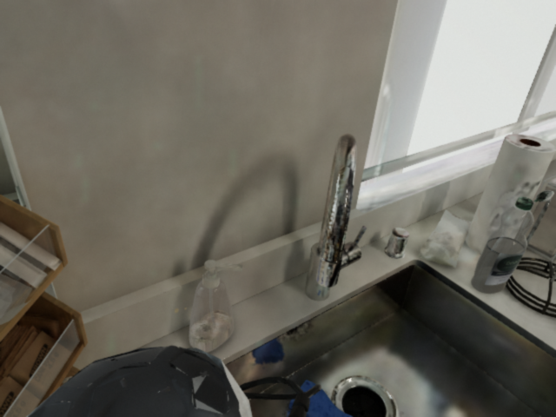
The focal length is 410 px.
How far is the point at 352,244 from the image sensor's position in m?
0.84

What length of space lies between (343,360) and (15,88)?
0.79 metres

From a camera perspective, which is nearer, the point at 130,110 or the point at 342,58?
the point at 130,110

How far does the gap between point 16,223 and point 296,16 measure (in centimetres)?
46.5

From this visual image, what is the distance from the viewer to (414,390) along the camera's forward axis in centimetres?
85.8

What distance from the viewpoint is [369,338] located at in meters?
0.96

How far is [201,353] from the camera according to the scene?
6.31 inches

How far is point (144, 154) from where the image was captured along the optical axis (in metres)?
0.57

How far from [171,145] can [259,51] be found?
188mm

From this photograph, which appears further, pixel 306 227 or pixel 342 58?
pixel 306 227

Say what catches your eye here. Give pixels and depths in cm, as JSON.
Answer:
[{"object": "black wire rack", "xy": [518, 291], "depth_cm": 86.5}, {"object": "clear pump bottle", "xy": [209, 323], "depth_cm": 66.6}, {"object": "dish soap bottle", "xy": [511, 237], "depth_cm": 80.9}, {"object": "brown organizer", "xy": [39, 232], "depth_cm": 43.9}]

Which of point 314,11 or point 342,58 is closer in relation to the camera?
point 314,11

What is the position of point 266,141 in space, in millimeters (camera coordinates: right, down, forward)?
(-20, -113, 687)

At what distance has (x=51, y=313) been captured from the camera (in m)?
0.51

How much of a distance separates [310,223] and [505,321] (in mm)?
441

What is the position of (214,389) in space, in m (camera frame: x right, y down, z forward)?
(-0.022, 0.062, 0.139)

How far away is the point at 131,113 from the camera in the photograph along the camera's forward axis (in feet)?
1.73

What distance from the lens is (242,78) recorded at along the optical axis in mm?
603
